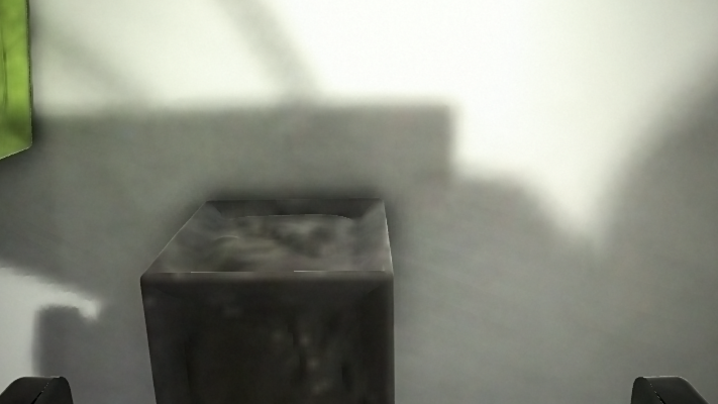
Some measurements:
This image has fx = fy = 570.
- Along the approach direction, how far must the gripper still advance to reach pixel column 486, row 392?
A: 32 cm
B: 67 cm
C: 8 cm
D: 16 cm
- C
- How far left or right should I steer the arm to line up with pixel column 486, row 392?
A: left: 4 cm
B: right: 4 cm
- B
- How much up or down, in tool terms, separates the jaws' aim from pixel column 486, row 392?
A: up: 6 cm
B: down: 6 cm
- B
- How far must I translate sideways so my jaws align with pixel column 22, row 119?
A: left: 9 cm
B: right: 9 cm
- A
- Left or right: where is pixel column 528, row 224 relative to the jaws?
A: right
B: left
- A
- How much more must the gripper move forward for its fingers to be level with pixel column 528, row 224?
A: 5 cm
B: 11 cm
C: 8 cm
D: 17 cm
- C
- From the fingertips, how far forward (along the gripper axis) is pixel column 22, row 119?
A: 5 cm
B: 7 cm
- B
